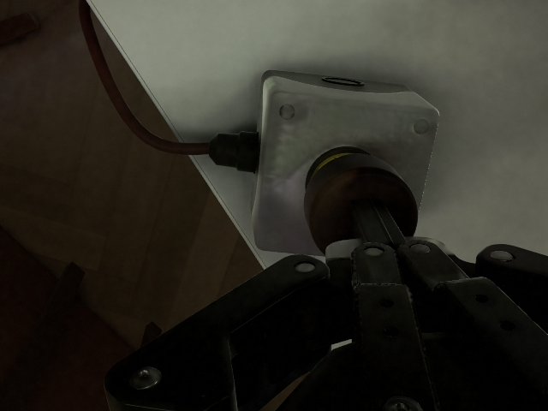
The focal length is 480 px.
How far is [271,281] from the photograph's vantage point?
0.11m

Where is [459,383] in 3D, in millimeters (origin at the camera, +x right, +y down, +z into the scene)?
(32, 30, 82)

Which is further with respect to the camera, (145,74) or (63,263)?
(63,263)

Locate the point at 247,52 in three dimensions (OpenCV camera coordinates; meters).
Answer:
(-0.013, -0.078, 0.245)

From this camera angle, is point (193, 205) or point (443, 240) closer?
point (443, 240)

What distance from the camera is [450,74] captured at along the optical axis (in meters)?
0.25

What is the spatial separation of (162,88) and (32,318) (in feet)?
2.85

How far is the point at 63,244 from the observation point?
1065 mm

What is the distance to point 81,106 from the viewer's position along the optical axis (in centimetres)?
96.3

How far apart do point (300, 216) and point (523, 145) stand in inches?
5.54

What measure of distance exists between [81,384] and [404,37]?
3.110 ft

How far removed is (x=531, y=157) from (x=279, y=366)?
0.22 m

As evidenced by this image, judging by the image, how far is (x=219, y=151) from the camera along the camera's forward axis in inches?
9.26

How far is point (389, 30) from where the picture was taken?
243 millimetres

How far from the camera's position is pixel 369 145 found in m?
0.20

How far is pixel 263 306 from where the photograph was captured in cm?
10.4

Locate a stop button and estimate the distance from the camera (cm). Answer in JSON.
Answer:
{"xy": [306, 142], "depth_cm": 20.3}

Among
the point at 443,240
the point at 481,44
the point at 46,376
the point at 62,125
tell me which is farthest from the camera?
the point at 62,125
